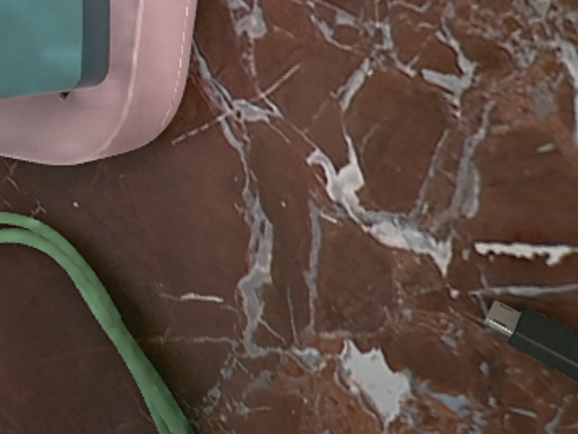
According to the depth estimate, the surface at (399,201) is 0.21 m from the camera.
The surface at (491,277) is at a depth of 0.21 m.
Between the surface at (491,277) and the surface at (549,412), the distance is 0.03 m.
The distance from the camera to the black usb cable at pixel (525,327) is 0.20 m.
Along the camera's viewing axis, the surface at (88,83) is 0.19 m out.
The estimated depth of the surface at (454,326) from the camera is 0.21 m.
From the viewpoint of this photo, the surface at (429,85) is 0.20 m away.
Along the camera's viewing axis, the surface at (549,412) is 0.21 m out.
